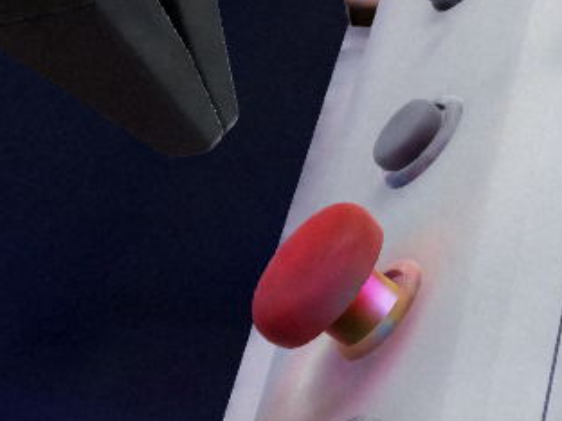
(1) Which is farther from the spot the photo was taken from, pixel (125, 103) or pixel (292, 411)?
a. pixel (292, 411)
b. pixel (125, 103)
Solution: a.
(2) Looking at this photo, what's the depth of pixel (307, 243)?
a. 503 mm
b. 1072 mm
c. 111 mm
d. 236 mm
Solution: a.
(3) What's the distance to the red stop button at (298, 277) from the camera position?
a. 283 mm
b. 497 mm
Solution: b.
(4) What is the direct line distance between pixel (307, 243) and the red stop button at (298, 277)?
Solution: 8 mm
(5) Which one is more in the foreground, pixel (523, 304) or pixel (445, 78)?
a. pixel (523, 304)
b. pixel (445, 78)
Solution: a.
